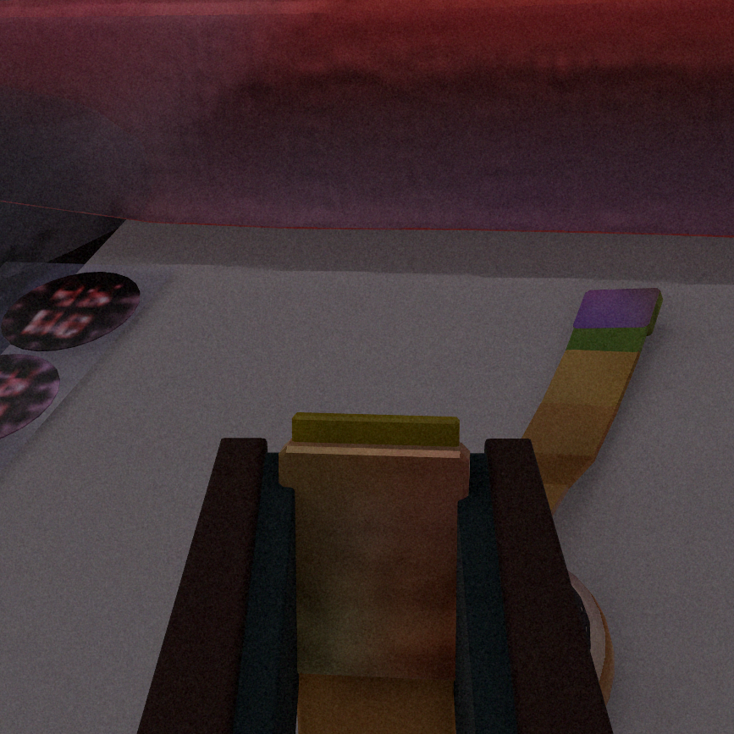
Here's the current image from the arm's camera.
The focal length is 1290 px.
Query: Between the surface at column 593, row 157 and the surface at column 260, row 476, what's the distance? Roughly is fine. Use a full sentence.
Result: The distance separating the surface at column 593, row 157 and the surface at column 260, row 476 is roughly 0.17 metres.
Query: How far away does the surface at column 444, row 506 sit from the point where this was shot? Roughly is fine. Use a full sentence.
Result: From where the picture was taken, the surface at column 444, row 506 is about 0.11 metres away.
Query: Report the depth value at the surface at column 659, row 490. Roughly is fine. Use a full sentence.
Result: The surface at column 659, row 490 has a depth from the camera of 0.22 metres.
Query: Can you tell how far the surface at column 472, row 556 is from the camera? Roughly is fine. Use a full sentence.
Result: In this image, the depth of the surface at column 472, row 556 is roughly 0.11 metres.
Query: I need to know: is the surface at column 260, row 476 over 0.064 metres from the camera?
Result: yes
